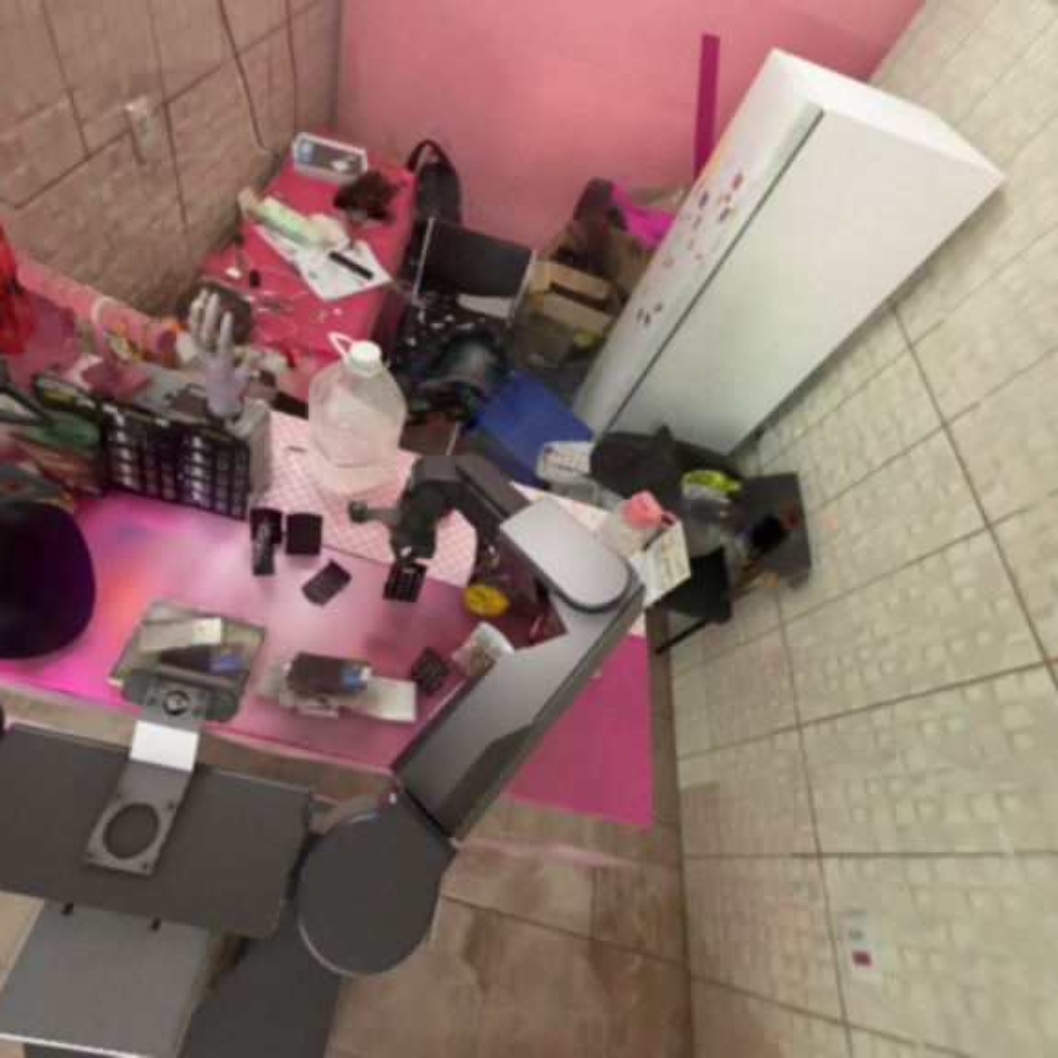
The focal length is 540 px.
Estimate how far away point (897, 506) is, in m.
1.463
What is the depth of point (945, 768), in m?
1.162
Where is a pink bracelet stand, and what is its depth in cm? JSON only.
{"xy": [65, 291], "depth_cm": 80.2}
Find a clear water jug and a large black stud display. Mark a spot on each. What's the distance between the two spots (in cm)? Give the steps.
Clear water jug: pixel (353, 406), depth ≈ 92.6 cm
Large black stud display: pixel (228, 463), depth ≈ 93.1 cm
Offset in the image plane ≈ 23.6 cm
Depth offset = 93.1 - 92.6 = 0.5 cm
Straight-line distance = √(offset in the image plane² + depth offset²) = √(23.6² + 0.5²) = 23.6 cm
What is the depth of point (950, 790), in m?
1.139
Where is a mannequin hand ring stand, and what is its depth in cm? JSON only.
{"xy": [230, 417], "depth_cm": 90.7}
